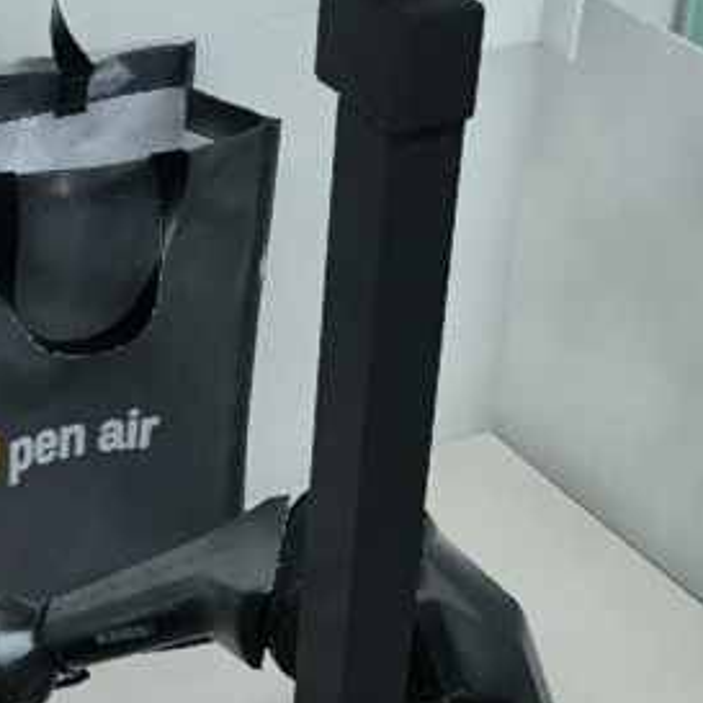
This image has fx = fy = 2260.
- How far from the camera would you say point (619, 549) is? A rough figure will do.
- 175 cm
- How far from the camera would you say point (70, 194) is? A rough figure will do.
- 136 cm
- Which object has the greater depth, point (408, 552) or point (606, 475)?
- point (606, 475)
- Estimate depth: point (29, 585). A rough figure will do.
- 152 cm
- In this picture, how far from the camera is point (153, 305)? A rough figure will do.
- 139 cm
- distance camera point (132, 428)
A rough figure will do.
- 150 cm
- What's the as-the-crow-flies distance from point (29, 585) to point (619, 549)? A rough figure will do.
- 48 cm
